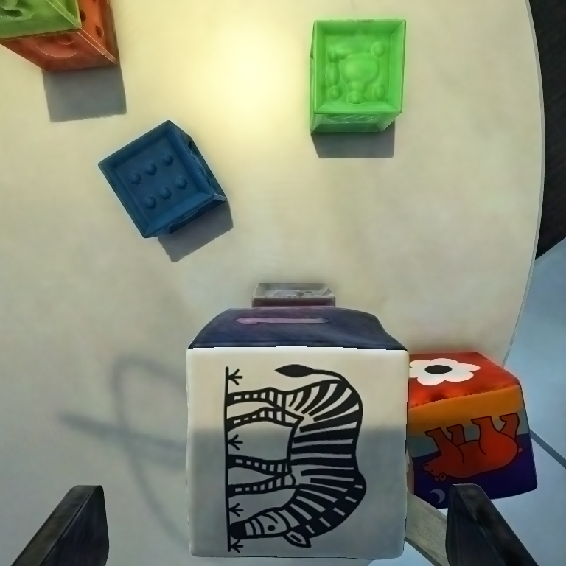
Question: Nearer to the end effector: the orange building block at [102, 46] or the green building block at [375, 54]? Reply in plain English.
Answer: The green building block — that one's closer.

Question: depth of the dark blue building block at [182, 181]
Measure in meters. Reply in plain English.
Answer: Close to 0.260 m.

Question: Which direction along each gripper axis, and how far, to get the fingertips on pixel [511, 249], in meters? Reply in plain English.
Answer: 0.179 m to the right, 0.048 m up and 0.212 m forward from the fingertips.

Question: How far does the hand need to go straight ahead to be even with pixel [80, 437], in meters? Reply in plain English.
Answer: Estimated 0.214 m.

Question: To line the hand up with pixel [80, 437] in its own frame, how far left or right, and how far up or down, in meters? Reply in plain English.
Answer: To line the gripper up with pixel [80, 437] in its own frame, it should move 0.170 m to the left and 0.111 m down.

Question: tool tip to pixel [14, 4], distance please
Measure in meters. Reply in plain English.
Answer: That's about 0.268 m.

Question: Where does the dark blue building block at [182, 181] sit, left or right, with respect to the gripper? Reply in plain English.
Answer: Left, I think.

